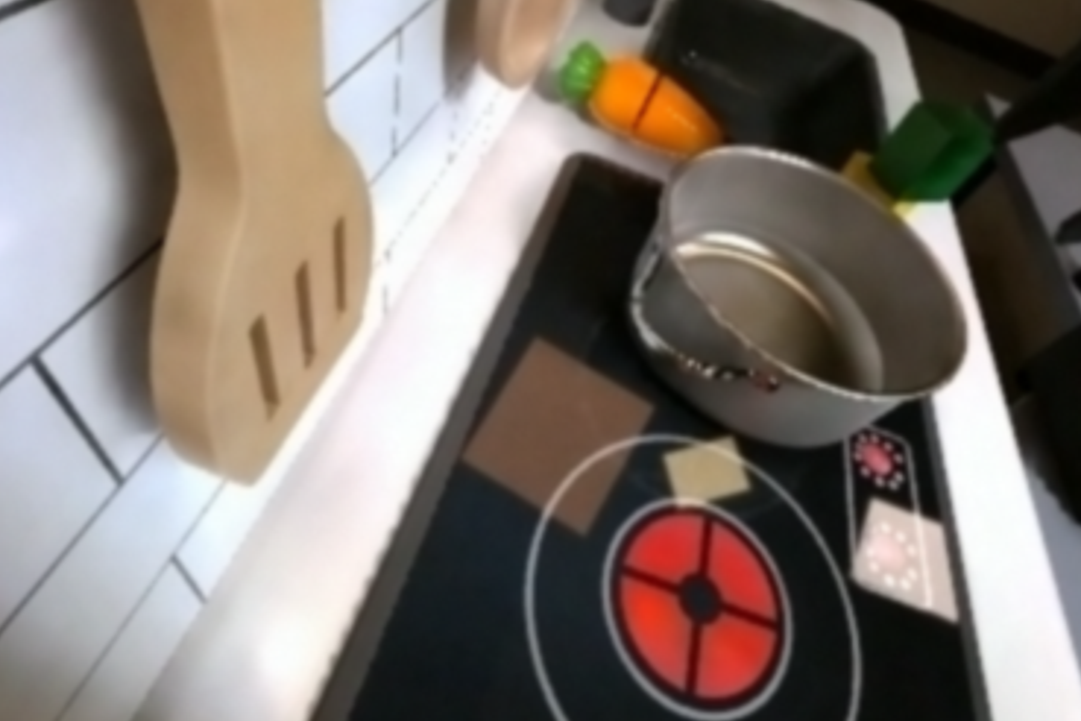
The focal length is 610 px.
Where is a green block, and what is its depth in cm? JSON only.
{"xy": [915, 153], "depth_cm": 28.3}
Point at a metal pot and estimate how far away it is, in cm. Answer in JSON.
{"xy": [777, 350], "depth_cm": 26.0}
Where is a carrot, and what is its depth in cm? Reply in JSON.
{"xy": [684, 130], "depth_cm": 31.4}
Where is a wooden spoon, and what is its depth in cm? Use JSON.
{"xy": [522, 33], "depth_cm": 17.1}
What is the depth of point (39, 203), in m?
0.066
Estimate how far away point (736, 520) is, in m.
0.206
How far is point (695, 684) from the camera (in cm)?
17.0
